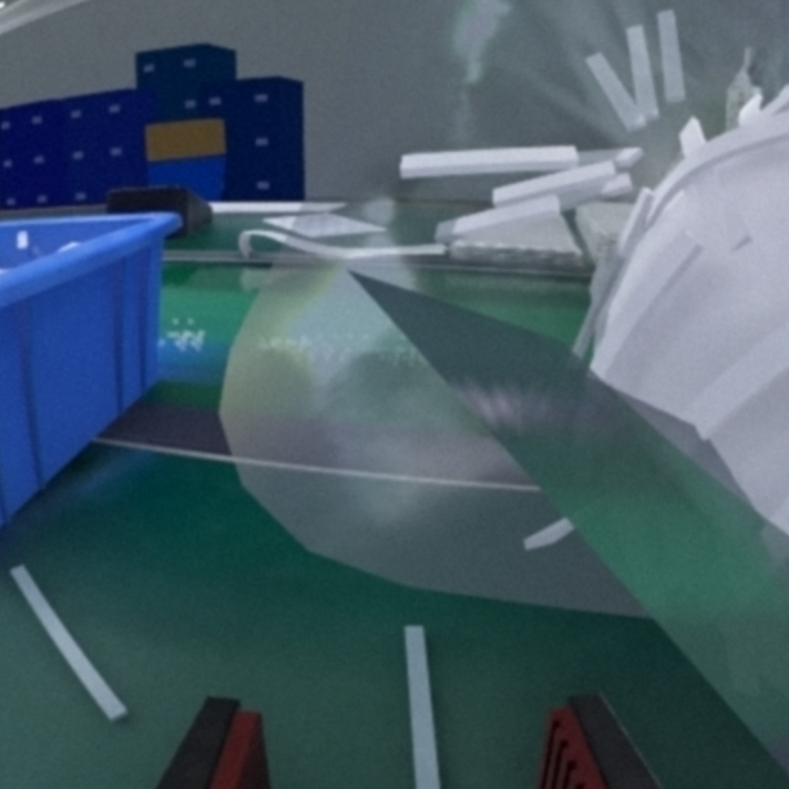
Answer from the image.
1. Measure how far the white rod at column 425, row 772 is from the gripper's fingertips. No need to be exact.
4 cm
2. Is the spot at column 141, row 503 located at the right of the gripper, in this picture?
no
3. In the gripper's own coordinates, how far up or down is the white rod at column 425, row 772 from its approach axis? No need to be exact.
3 cm down
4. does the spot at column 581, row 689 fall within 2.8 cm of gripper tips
no
